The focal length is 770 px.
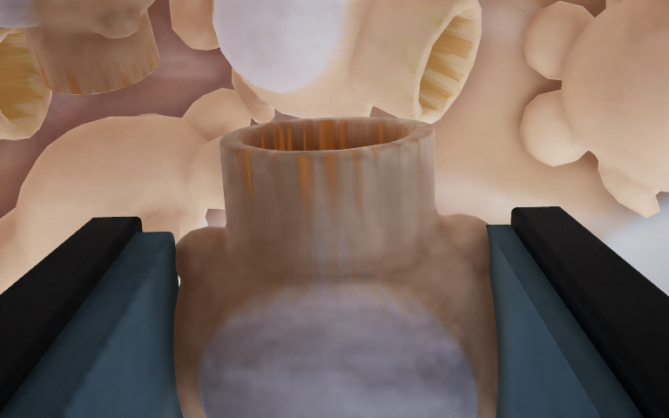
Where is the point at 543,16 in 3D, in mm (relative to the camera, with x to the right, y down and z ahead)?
(31, -29, 115)

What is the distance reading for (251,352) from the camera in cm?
5.4

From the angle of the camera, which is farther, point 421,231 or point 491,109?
point 491,109

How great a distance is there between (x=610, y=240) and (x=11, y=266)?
0.092 meters

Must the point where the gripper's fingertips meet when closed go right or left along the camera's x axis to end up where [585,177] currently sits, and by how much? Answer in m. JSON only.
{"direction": "right", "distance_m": 0.040}

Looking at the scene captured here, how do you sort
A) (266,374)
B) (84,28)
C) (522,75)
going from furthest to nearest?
1. (522,75)
2. (84,28)
3. (266,374)

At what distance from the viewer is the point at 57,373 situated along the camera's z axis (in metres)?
0.041

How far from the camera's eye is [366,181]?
0.186ft

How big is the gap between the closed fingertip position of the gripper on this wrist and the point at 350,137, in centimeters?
2.2

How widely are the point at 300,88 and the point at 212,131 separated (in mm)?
19

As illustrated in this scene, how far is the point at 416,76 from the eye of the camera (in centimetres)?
9.2

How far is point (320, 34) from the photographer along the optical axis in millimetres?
91

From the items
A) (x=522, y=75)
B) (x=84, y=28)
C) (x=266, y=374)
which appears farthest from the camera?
(x=522, y=75)

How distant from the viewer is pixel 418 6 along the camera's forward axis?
0.302ft

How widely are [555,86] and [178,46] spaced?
5.9 cm

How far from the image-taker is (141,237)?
0.205 ft

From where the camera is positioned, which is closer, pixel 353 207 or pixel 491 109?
pixel 353 207

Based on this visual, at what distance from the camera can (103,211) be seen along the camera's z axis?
100mm

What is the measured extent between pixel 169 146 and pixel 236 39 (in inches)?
0.77

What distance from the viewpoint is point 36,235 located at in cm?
10.2

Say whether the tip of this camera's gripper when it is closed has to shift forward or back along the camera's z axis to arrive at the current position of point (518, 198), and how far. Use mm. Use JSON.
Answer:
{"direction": "forward", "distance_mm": 54}

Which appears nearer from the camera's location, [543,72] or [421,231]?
[421,231]

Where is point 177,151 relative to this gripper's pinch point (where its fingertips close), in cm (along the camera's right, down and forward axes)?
(-2.1, -2.3, 3.6)

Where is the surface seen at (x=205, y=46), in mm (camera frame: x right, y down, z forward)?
(-19, -24, 115)

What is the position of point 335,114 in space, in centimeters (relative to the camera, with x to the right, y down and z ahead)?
(0.0, -1.3, 10.5)

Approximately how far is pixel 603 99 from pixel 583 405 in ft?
0.241

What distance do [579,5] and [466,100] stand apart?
0.071ft
